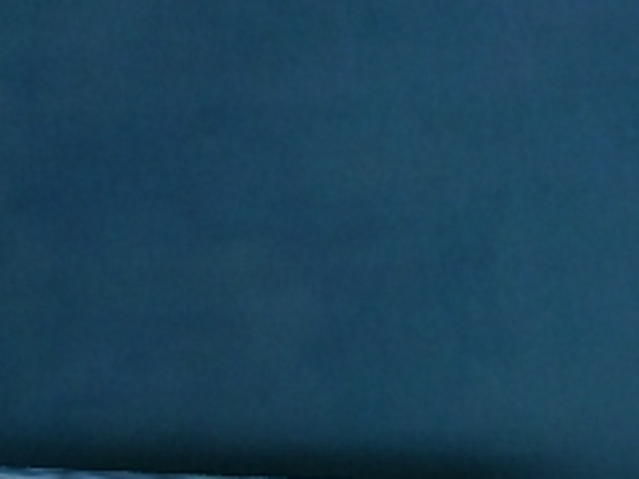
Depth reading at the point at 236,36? The z-distance from the camera to the point at 236,36 is 21.9 cm.
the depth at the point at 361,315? The point at 361,315 is at a depth of 22.3 cm.
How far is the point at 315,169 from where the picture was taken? In camera coordinates, the point at 315,169 has a depth of 22.1 cm.
